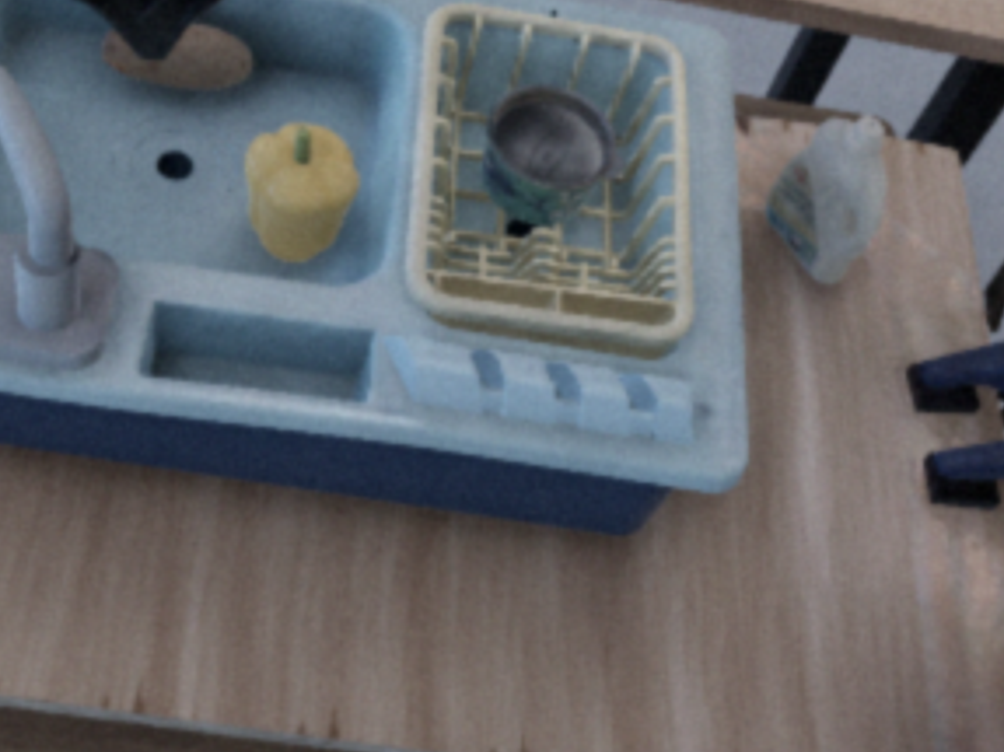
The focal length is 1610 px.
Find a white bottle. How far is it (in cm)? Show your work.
Pixel: (823, 204)
Endpoints: (794, 154), (877, 227)
Apparent size = sqrt((877 - 794)^2 + (227 - 154)^2) = 111 px
Actual size: about 5.7 cm
Distance = focal length * actual size / apparent size = 1610 * 5.7 / 111 = 82.7 cm
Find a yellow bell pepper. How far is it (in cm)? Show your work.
Pixel: (281, 166)
Endpoints: (248, 192), (356, 192)
Apparent size = 356 - 248 = 108 px
Actual size: about 4.9 cm
Distance = focal length * actual size / apparent size = 1610 * 4.9 / 108 = 73.0 cm
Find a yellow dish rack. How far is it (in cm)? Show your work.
Pixel: (488, 302)
Endpoints: (413, 169), (688, 192)
Apparent size = sqrt((688 - 413)^2 + (192 - 169)^2) = 276 px
Actual size: about 13.0 cm
Distance = focal length * actual size / apparent size = 1610 * 13.0 / 276 = 75.8 cm
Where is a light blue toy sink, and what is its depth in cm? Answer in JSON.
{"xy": [82, 190], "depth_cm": 76.7}
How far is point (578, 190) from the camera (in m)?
0.770
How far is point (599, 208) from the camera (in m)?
0.812
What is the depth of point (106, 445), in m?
0.696
